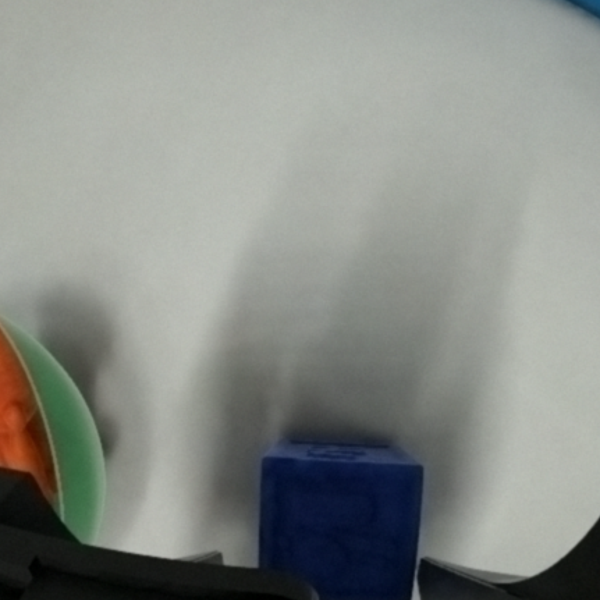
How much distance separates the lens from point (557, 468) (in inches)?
7.03

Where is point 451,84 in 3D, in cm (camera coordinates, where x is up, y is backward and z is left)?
(12.4, -22.3, -8.3)

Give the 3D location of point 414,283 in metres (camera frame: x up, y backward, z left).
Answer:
(0.008, -0.202, -0.053)

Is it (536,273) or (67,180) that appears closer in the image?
(536,273)

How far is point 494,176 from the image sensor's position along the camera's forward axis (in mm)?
210

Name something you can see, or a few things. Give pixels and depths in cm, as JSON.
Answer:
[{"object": "blue block", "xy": [358, 536], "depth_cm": 13.2}]

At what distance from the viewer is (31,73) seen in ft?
0.825

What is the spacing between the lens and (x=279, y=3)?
24.4 centimetres

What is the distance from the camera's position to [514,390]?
188 millimetres

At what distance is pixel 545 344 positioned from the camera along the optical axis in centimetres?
19.1

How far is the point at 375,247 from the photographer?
20.6 centimetres

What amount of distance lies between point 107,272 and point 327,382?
124mm

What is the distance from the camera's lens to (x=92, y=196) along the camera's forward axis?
0.734ft

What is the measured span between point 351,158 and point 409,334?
0.093m

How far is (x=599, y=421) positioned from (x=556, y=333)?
0.167ft

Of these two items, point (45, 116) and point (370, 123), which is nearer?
point (370, 123)

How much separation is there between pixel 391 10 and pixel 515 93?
93 mm
